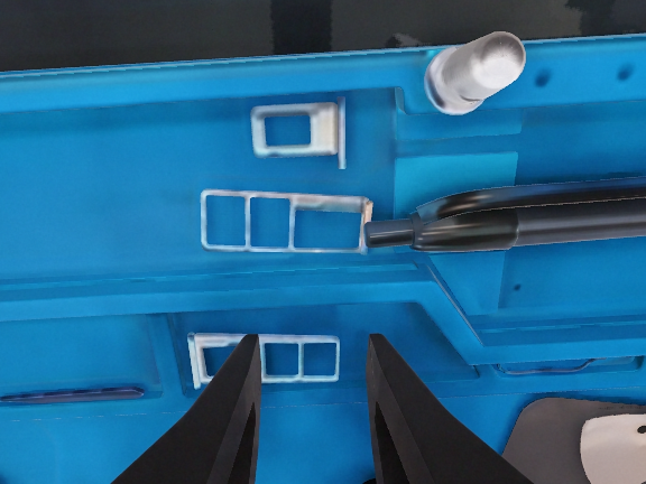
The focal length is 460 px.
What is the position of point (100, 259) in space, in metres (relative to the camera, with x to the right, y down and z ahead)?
(-0.052, 0.004, 0.106)

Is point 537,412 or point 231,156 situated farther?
point 537,412

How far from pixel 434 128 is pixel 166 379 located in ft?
0.292

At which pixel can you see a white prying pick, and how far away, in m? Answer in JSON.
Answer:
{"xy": [609, 461], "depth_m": 0.135}

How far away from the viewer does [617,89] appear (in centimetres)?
8.8

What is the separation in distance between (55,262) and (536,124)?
0.112m

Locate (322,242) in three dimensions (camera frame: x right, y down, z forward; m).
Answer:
(0.000, 0.000, 0.107)

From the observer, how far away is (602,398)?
0.131 meters

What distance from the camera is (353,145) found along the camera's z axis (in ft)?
0.323

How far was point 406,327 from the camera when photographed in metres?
0.118

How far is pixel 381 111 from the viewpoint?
0.315ft

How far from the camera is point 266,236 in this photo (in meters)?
0.106

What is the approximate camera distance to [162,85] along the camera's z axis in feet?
0.274

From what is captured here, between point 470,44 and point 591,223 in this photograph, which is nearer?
point 470,44

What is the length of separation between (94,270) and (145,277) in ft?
0.042

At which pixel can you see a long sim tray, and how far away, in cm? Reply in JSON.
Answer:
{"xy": [315, 198], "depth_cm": 10.1}

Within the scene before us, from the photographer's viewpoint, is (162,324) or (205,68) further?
(162,324)

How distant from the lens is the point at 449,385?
0.403 ft

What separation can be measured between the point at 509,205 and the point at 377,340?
0.039 m
